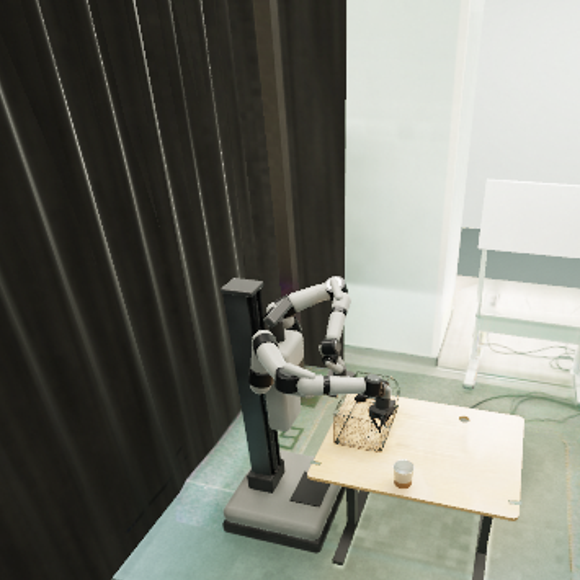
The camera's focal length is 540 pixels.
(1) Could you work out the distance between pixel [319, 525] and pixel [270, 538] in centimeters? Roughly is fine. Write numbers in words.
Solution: twenty-five centimetres
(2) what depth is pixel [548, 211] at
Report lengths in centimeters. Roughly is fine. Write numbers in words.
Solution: two hundred eighty-eight centimetres
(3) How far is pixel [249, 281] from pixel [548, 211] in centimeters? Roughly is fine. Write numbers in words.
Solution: one hundred seventy-nine centimetres
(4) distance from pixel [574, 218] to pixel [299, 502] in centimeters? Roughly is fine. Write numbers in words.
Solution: two hundred ten centimetres
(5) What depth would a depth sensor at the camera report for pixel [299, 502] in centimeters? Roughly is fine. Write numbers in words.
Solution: two hundred thirty-seven centimetres
